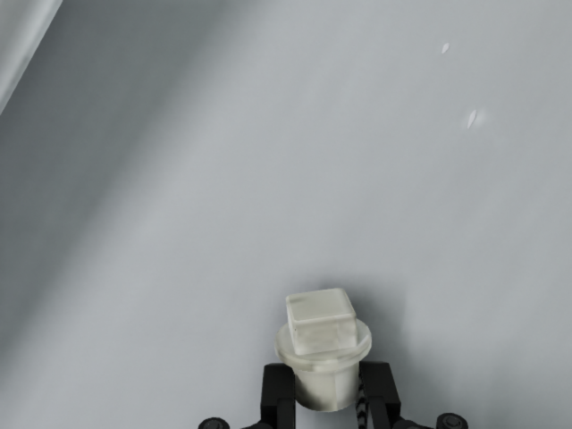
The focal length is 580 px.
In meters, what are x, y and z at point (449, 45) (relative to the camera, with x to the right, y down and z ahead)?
(0.047, -0.049, 0.168)

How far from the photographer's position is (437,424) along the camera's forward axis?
0.139 m

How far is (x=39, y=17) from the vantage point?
12.2 centimetres

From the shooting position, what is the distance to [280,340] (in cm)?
16.0

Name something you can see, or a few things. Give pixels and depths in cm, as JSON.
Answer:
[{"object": "plug", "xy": [307, 344], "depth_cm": 15.1}]

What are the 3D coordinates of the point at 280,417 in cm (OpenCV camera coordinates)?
(-0.1, 5.0, 14.2)

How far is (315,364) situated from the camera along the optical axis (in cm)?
14.8

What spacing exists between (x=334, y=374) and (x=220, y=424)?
0.033m

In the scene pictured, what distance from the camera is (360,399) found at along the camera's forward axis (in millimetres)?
157

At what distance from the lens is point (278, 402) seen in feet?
0.483

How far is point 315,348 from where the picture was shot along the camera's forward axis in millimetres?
152

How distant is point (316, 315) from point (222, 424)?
0.117ft

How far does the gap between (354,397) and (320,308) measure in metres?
0.027

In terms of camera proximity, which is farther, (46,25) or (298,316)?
(298,316)

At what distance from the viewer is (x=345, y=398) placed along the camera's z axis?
0.515ft

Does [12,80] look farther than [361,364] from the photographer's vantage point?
No
